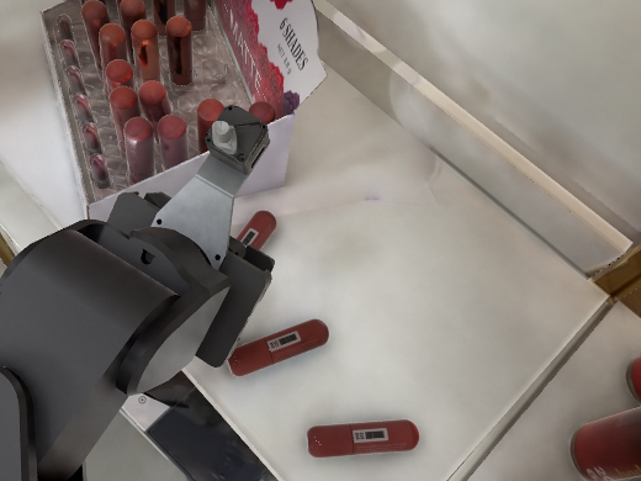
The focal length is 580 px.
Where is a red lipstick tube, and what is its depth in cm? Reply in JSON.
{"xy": [403, 431], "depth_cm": 39.9}
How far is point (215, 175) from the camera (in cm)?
31.8
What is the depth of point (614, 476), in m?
0.385
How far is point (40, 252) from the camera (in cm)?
24.2
